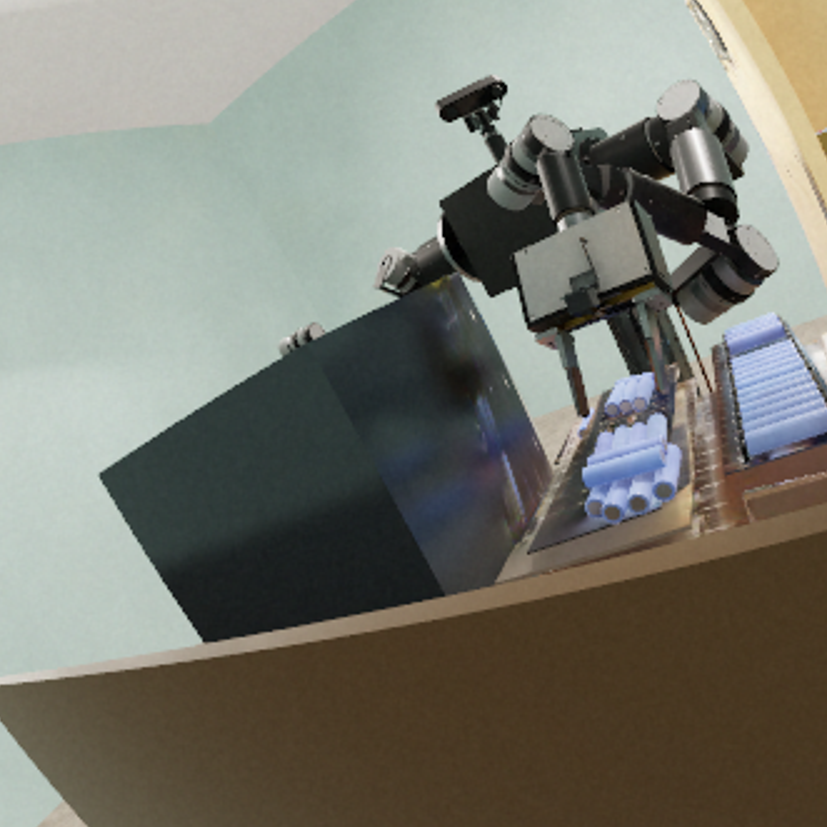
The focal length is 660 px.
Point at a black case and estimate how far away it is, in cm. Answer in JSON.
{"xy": [383, 458], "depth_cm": 46.8}
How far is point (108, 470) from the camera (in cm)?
60.2
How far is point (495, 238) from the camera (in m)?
1.325
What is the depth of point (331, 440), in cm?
46.5
